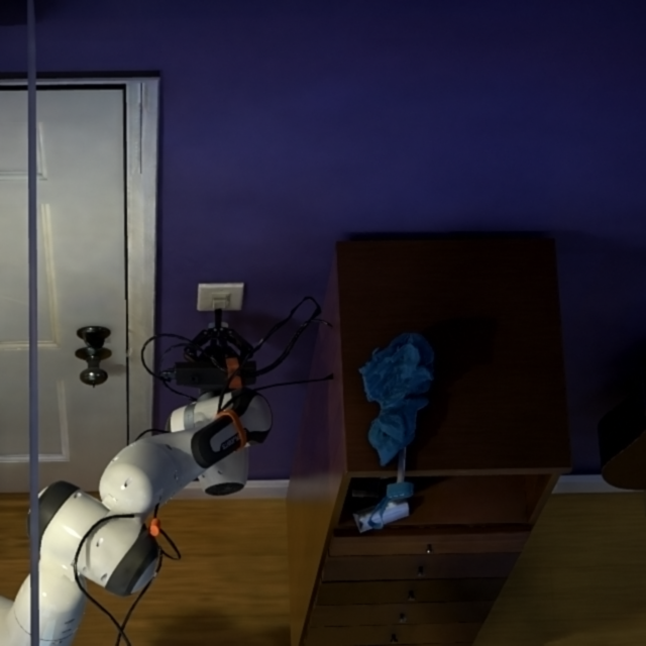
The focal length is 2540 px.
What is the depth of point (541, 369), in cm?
417.6
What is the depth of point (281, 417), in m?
5.163
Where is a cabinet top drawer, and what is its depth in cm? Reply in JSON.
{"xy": [499, 534], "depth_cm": 448.3}
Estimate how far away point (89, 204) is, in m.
4.099
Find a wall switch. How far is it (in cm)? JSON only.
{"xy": [232, 297], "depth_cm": 448.8}
